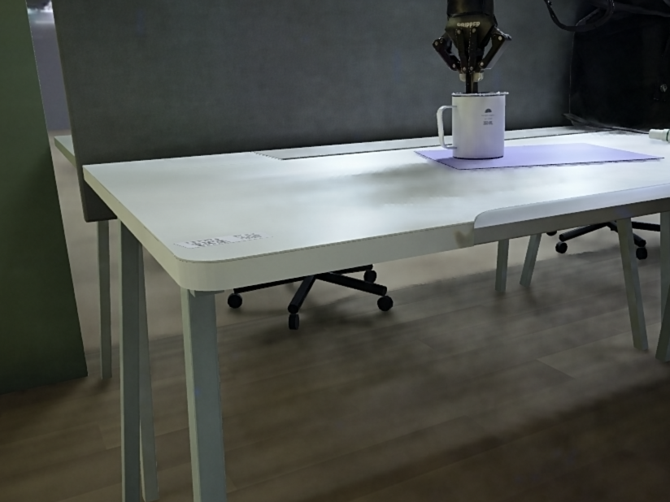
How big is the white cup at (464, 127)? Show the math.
Actual span ≈ 10.7 cm
Edge pixels: (438, 127), (504, 127)
Span in the image = 504 - 438 = 66 px
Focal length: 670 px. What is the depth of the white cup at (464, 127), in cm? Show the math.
Depth = focal length × actual span / span in the image = 670 × 10.7 / 66 = 108.6 cm
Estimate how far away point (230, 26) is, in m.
1.254
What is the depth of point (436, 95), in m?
1.498
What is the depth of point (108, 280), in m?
1.903
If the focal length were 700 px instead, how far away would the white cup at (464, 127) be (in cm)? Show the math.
Depth = focal length × actual span / span in the image = 700 × 10.7 / 66 = 113.5 cm
